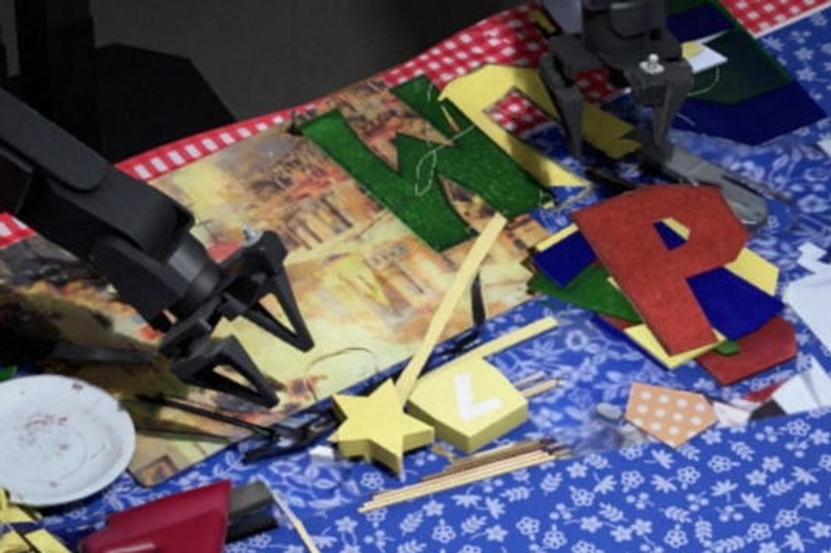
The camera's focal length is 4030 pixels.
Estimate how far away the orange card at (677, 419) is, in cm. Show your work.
Real size ≈ 7.3 cm
Edges: (626, 410), (712, 426)
Size in the image = sqrt((712 - 626)^2 + (426 - 410)^2) = 87 px
Depth = focal length * real size / size in the image = 4030 * 7.3 / 87 = 338.1 cm
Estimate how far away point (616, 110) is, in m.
3.66
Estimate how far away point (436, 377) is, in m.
3.40
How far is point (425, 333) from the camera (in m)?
3.46
